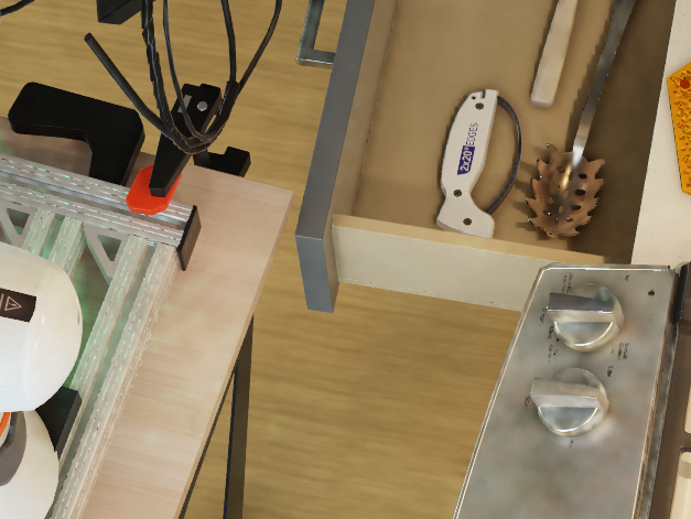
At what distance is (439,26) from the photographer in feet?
7.94

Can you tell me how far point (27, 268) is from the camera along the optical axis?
5.567 ft

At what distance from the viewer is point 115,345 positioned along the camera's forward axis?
2109mm

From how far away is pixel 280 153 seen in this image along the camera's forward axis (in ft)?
10.39

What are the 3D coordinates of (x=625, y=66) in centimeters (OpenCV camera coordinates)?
(24.3, -16.8, 239.5)

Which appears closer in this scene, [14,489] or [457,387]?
[14,489]

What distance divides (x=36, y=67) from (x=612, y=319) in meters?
1.32

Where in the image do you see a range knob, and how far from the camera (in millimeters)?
(576, 395), 2030 millimeters

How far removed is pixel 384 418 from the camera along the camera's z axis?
3.04 metres

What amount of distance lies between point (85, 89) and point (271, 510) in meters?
0.56

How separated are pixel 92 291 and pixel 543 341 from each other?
35.6 centimetres

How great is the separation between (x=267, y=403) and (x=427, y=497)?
0.682 feet

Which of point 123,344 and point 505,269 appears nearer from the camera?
point 123,344

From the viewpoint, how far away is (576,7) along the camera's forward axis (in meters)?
2.42

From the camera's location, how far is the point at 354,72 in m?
2.25

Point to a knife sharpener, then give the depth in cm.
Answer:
[468,119], 236.8 cm

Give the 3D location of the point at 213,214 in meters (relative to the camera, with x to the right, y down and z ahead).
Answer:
(-0.105, -0.036, 2.180)

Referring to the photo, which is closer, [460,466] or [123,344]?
[123,344]

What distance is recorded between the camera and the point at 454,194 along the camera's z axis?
2.34 m

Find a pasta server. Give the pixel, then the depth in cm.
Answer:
(583, 166), 234.5 cm
